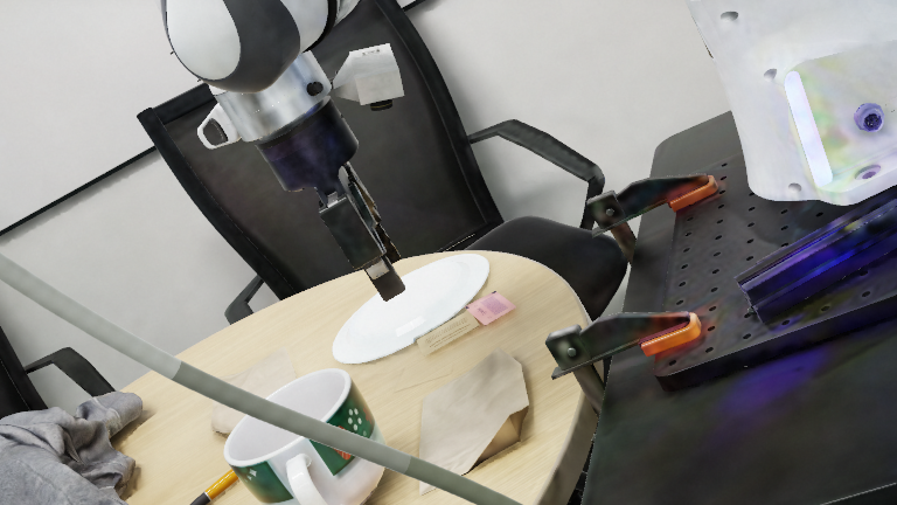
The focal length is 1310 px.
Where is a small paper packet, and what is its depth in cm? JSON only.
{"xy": [468, 325], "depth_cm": 125.1}
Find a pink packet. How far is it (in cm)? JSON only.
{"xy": [492, 304], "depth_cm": 126.2}
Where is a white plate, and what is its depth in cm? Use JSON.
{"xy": [443, 295], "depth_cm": 131.9}
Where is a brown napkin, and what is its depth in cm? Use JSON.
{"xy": [477, 405], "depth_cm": 110.4}
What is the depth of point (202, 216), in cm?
238.2
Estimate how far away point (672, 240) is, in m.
0.993
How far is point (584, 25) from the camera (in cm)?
220.1
